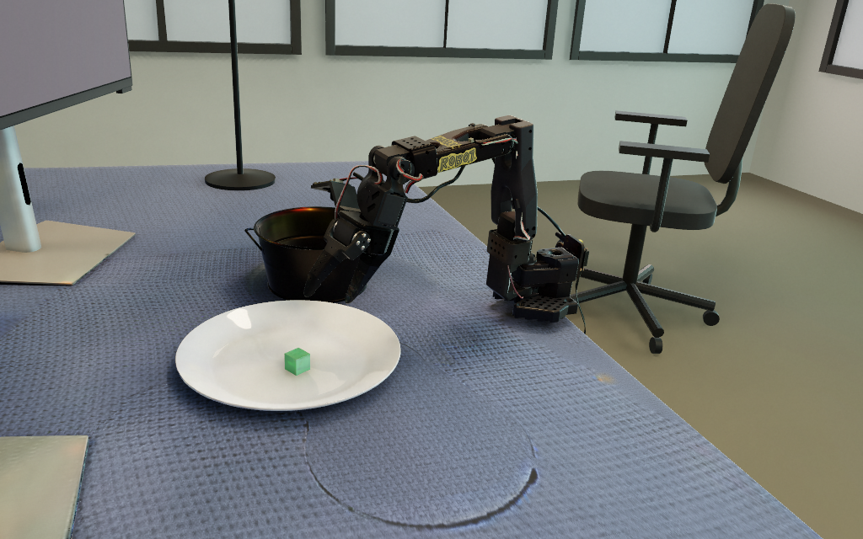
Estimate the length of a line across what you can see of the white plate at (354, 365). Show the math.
True span ≈ 24.4 cm
Edge pixels: (175, 355), (400, 355)
Span in pixels = 400 - 175 = 225 px
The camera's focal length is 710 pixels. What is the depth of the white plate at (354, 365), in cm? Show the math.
Depth = focal length · true span / span in pixels = 710 · 24.4 / 225 = 77.0 cm
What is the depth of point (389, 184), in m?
0.733
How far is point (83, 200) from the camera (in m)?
1.276
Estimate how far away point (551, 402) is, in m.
0.754
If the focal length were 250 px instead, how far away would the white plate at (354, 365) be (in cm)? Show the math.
Depth = focal length · true span / span in pixels = 250 · 24.4 / 225 = 27.1 cm
